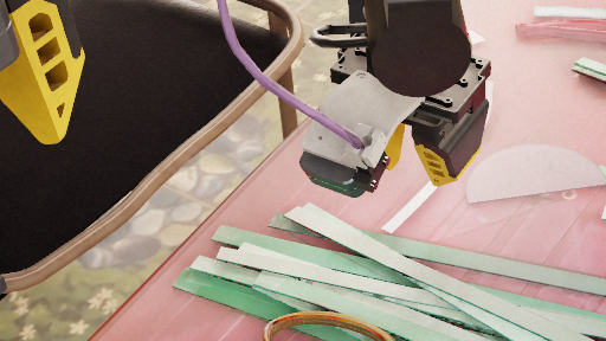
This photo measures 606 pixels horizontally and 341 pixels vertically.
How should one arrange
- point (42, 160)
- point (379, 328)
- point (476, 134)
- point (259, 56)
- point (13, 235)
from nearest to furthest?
point (379, 328), point (476, 134), point (13, 235), point (42, 160), point (259, 56)

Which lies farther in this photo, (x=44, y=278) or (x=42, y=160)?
(x=42, y=160)

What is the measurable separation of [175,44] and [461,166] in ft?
2.058

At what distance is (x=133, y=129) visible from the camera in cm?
132.4

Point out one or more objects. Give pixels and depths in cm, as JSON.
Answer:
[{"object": "flat semicircle", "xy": [559, 172], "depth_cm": 93.6}, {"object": "white strip", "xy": [407, 208], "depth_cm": 91.5}, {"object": "green strip", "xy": [470, 309], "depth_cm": 83.3}]

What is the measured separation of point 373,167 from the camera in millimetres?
789

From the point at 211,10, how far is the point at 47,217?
363mm

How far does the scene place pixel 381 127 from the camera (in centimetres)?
81.1

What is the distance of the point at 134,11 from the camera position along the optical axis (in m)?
1.492

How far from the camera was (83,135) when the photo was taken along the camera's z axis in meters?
1.324

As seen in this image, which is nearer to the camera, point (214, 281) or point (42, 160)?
point (214, 281)

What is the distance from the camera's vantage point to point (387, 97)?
82.6 centimetres

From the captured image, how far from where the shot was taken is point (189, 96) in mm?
1359

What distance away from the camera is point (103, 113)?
1.350 m

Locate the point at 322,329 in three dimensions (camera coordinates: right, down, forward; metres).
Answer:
(0.013, 0.104, 0.842)

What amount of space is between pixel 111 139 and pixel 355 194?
0.543 m

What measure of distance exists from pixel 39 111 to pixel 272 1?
3.030ft

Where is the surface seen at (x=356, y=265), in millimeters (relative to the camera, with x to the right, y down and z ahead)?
(37, 65, 882)
